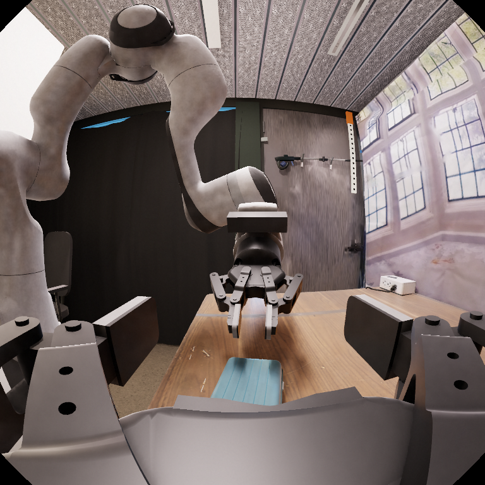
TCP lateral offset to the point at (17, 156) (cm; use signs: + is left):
+36.2
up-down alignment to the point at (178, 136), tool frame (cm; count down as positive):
-22.1
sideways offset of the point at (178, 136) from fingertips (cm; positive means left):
+12.4
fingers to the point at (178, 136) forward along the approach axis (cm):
28.1
